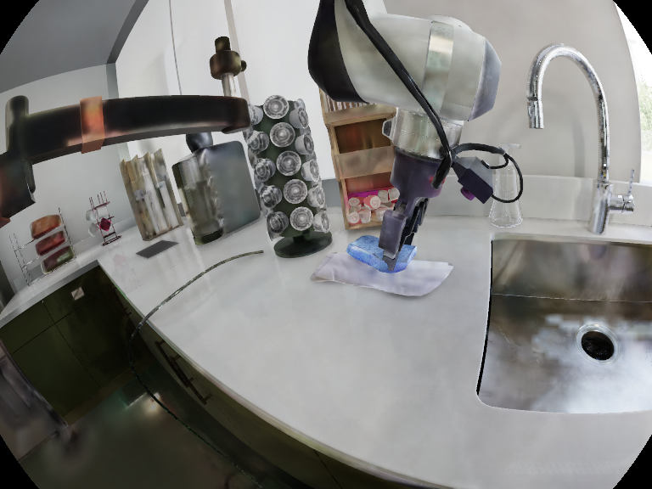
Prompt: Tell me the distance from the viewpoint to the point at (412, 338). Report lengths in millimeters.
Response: 280

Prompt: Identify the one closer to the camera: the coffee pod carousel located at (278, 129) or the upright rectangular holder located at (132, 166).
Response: coffee pod carousel

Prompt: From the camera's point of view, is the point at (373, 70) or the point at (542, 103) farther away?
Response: point at (542, 103)

